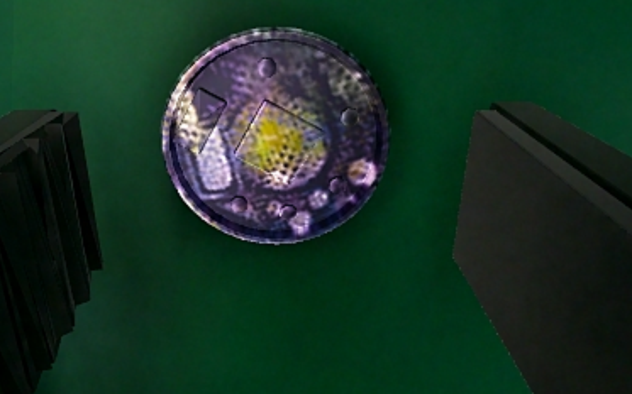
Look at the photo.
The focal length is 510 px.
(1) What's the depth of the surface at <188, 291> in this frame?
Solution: 12.0 cm
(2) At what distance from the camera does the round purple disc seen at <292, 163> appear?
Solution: 10.0 cm
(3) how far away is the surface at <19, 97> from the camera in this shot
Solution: 9.7 cm
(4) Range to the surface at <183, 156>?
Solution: 9.9 cm
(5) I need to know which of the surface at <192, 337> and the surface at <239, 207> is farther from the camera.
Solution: The surface at <192, 337>
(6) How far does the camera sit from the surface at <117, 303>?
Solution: 12.0 cm
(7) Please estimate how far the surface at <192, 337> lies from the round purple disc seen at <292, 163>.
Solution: 5.6 cm
